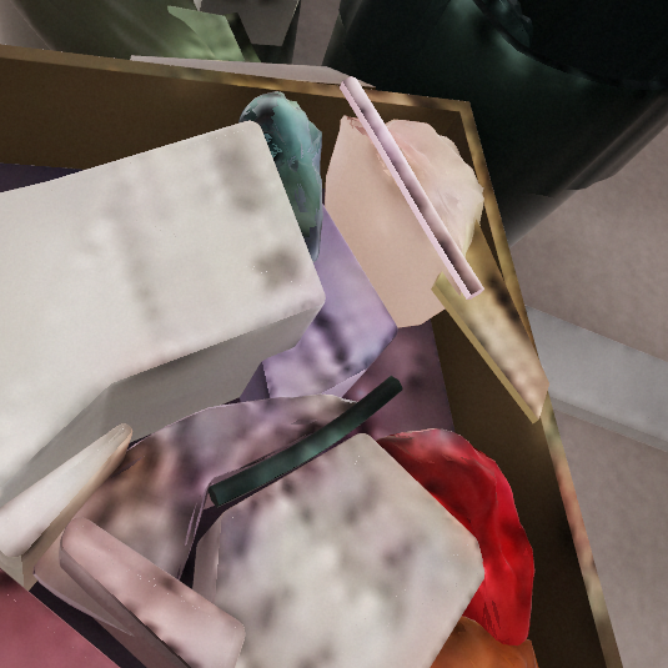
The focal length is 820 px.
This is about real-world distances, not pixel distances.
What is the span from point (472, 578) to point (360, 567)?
0.125ft

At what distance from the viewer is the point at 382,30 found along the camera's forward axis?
0.36 m

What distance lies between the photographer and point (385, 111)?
1.079 feet

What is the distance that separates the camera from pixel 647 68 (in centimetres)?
46.4

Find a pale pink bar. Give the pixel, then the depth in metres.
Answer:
(180, 659), 0.215 metres

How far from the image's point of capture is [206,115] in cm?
31.8

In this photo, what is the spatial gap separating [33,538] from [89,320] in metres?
0.06

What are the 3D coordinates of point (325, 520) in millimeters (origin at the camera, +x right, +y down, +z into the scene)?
(-3, 58, 258)

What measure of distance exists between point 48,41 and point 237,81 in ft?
0.39

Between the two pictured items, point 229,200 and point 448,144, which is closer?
point 229,200

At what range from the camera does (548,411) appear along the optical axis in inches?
11.28

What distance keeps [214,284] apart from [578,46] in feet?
1.24

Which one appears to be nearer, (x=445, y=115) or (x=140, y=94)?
(x=140, y=94)

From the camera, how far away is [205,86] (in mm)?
303

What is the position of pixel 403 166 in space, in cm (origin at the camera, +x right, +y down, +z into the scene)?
(2.5, -6.1, 29.7)

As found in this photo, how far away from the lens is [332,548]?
0.836 ft

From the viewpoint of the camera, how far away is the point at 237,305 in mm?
249
